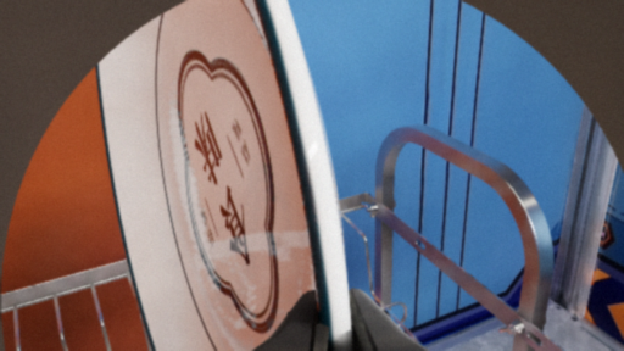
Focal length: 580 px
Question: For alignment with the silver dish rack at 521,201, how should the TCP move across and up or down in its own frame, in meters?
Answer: 0.11 m to the right; 0.06 m down

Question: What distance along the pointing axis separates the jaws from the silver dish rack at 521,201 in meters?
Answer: Roughly 0.19 m

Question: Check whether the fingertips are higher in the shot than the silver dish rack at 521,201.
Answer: No

